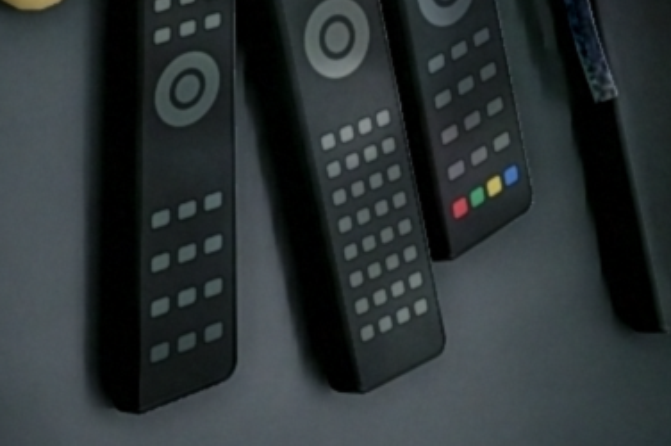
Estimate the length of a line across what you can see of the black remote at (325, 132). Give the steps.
Physical size ≈ 5.0 cm
Edges: (278, 142), (403, 117)
Size in the image = √((403 - 278)² + (142 - 117)²) = 127 px
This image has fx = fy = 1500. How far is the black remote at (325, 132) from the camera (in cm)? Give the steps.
Depth = focal length · physical size / size in the image = 1500 · 5.0 / 127 = 59.1 cm
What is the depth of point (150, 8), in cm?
54.2
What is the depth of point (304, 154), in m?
0.563
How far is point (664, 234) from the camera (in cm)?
63.6
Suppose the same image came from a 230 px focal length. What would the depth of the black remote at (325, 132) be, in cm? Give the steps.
Depth = focal length · physical size / size in the image = 230 · 5.0 / 127 = 9.1 cm
